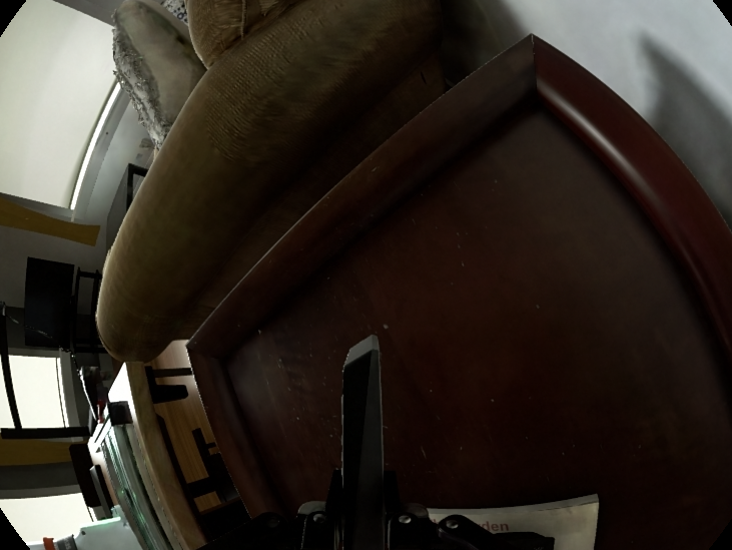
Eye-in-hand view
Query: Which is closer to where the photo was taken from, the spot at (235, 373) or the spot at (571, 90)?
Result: The spot at (571, 90) is closer.
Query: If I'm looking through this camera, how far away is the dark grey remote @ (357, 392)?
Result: The camera is 12.0 cm from the dark grey remote @ (357, 392).
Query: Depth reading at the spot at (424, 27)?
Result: The spot at (424, 27) sits about 29.6 cm away.
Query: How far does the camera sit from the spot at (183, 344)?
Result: That's 159.3 cm.
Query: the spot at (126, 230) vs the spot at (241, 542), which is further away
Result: The farther one is the spot at (126, 230).
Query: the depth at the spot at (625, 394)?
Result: The depth is 11.6 cm.
